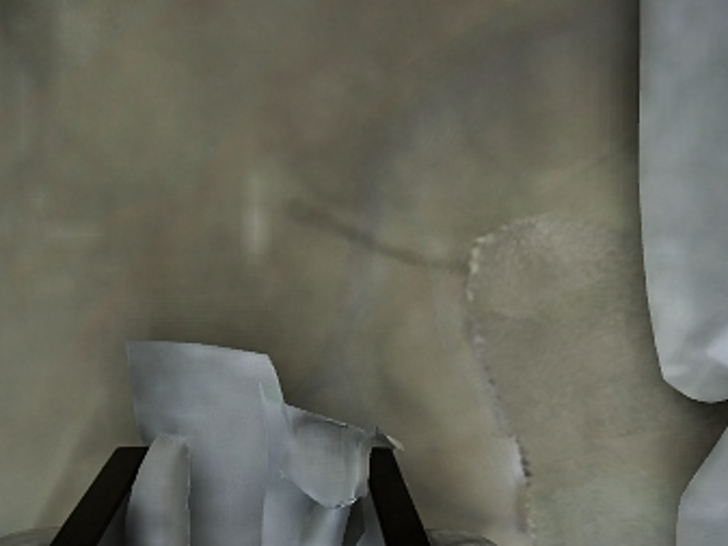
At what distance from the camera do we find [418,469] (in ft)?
0.487

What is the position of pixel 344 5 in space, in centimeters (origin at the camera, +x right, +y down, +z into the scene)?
(-0.5, -4.4, 10.5)

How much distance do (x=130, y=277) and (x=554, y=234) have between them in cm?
9.4

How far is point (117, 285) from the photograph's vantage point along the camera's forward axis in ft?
0.388

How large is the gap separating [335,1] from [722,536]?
0.441 ft

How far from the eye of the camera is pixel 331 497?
87 mm

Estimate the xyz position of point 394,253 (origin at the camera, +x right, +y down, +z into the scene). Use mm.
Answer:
(6, -3, 130)

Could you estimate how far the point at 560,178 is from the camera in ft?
0.428

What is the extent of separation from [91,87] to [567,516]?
156 millimetres

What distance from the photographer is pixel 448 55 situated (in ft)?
0.362

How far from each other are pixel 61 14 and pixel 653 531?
17.8 centimetres

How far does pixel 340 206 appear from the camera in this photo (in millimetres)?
124

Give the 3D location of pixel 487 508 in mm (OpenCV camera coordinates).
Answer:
(33, 66, 155)

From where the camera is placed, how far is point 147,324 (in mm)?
122

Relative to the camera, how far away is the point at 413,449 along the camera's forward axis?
14.8 cm

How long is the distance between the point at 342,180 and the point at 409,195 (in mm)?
15

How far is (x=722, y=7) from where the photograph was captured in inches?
3.84
